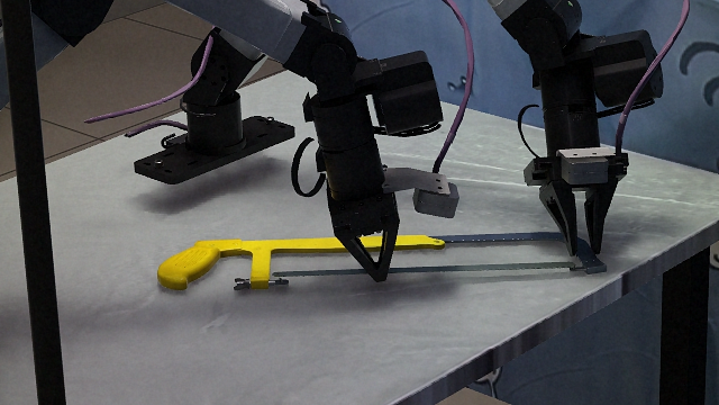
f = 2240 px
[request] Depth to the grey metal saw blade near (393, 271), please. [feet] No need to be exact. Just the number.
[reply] 8
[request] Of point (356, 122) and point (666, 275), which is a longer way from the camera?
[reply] point (666, 275)
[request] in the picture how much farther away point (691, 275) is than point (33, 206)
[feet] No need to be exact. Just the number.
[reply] 3
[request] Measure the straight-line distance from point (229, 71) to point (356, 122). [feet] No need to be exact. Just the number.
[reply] 1
